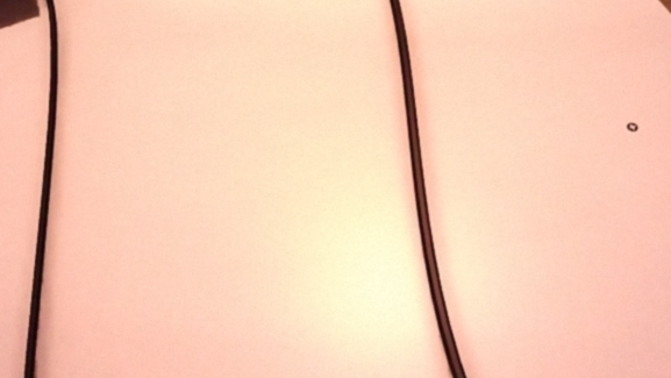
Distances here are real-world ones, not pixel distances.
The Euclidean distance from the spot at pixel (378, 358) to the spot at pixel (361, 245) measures 5.1 centimetres.
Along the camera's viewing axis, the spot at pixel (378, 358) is 31.3 centimetres out.
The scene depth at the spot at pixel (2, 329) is 32.8 centimetres.
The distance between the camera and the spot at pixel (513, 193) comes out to 34.7 centimetres.
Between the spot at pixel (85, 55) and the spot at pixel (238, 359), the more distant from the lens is the spot at pixel (85, 55).
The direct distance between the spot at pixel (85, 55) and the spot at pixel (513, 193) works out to 23.8 centimetres.
